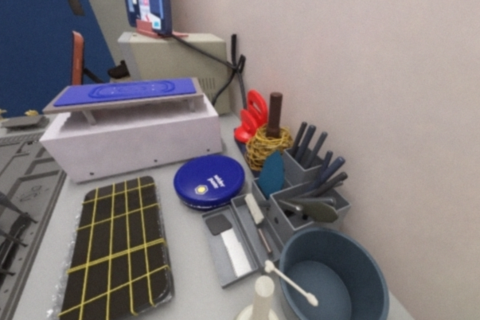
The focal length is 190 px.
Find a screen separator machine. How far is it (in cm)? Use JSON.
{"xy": [99, 134], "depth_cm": 23.5}
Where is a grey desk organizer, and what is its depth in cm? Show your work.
Pixel: (293, 191)
Edges: (216, 269), (341, 156)
Apparent size = √((341 − 216)² + (269 − 156)²) = 169 px
Actual size ≈ 16.4 cm
Depth = focal length × actual size / apparent size = 190 × 16.4 / 169 = 18.4 cm
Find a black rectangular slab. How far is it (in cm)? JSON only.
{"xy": [136, 260], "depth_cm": 17.1}
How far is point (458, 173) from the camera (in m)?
0.116
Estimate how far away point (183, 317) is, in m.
0.157
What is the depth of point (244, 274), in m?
0.177
